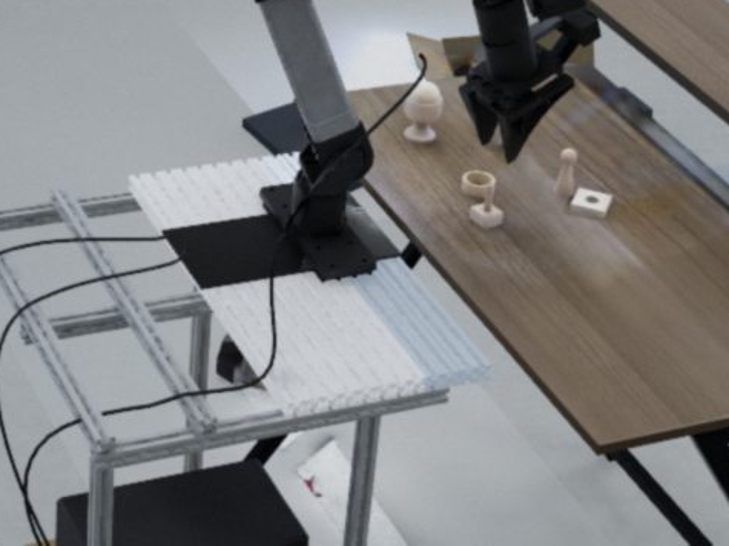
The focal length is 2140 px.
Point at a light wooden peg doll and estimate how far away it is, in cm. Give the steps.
Position in the image: (564, 189)
Edges: (563, 196), (567, 148)
Apparent size = √((567 - 563)² + (196 - 148)²) = 48 px
True size ≈ 6.1 cm
Distance from the camera = focal length × true size / apparent size = 2140 × 6.1 / 48 = 272.0 cm
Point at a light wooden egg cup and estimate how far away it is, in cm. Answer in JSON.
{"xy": [413, 109], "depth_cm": 270.7}
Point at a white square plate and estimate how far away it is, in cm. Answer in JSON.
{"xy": [582, 203], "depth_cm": 261.8}
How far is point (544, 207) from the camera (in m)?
2.619
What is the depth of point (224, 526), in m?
2.425
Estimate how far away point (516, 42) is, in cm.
242.2
